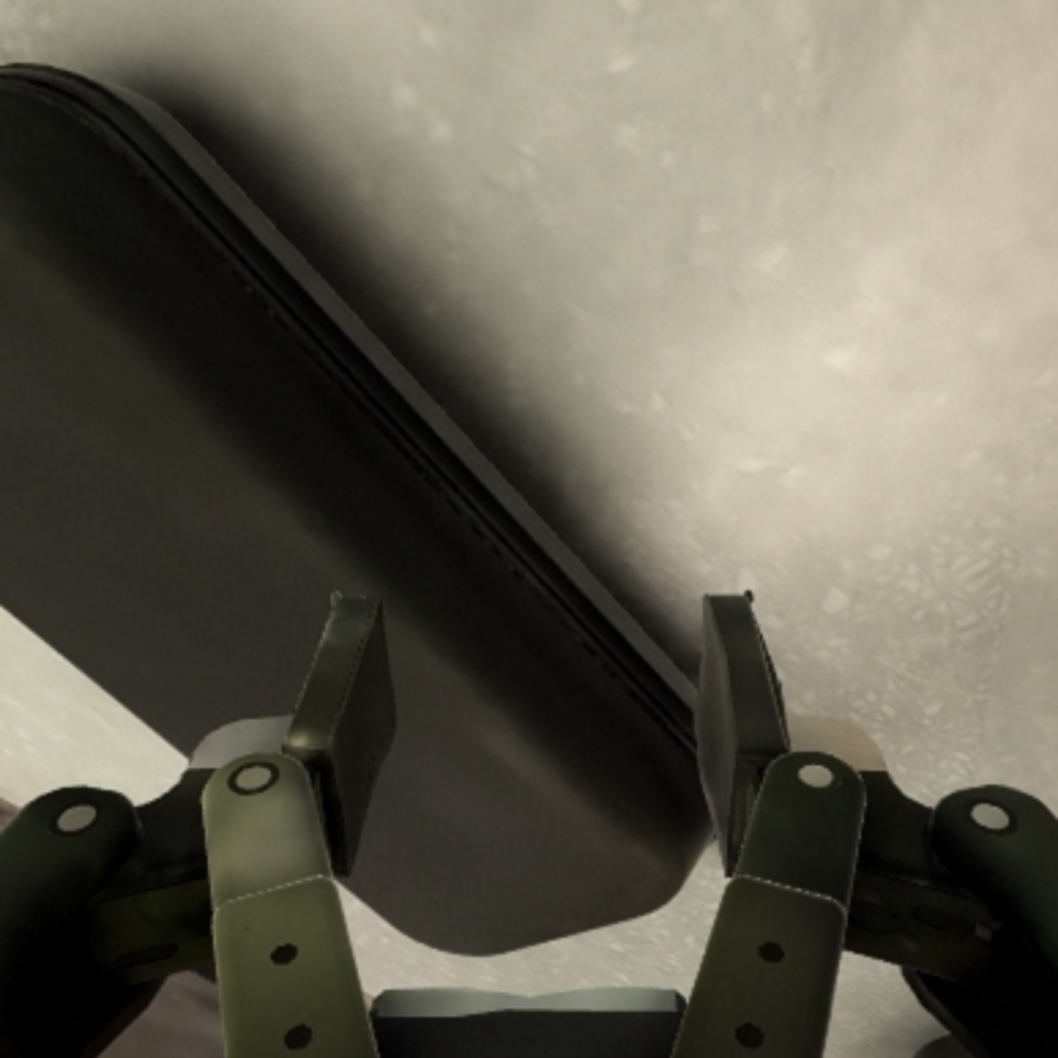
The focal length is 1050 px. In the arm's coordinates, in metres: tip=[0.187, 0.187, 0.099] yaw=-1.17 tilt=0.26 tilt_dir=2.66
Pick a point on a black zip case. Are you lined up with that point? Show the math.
Black zip case: pixel (148, 405)
Where the gripper would land: (624, 398)
Offset right in the picture: about -0.078 m
Offset up in the picture: about 0.022 m
Picture right, in the arm's axes = (cos(yaw), sin(yaw)) = (cos(-1.17), sin(-1.17)) = (0.390, -0.921)
Picture up, in the arm's axes = (-sin(yaw), cos(yaw)) = (0.921, 0.390)
Move = offset right * picture right + offset up * picture up = -0.078 * (0.390, -0.921) + 0.022 * (0.921, 0.390) = (-0.010, 0.080) m
Target = tip + move = (0.187, 0.187) + (-0.010, 0.080) = (0.177, 0.267) m
Distance to move = sqrt((-0.010)^2 + 0.080^2) = 0.081 m
Lined up (within 0.02 m)? 0.081 >= 0.02, so no
